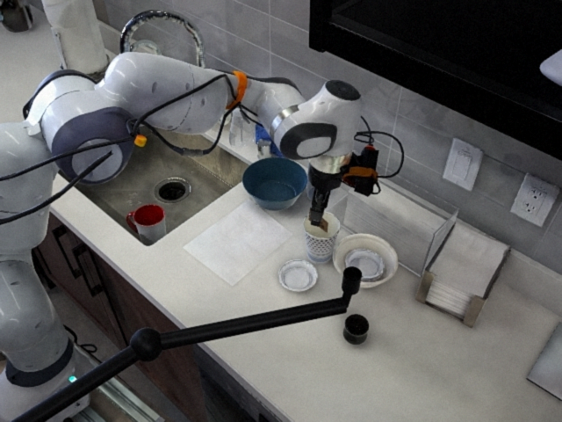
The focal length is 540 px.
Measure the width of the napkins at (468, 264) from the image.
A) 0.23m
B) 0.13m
B)
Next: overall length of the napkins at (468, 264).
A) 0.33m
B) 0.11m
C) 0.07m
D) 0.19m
D)
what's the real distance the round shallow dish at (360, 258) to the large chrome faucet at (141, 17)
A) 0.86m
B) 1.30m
A)
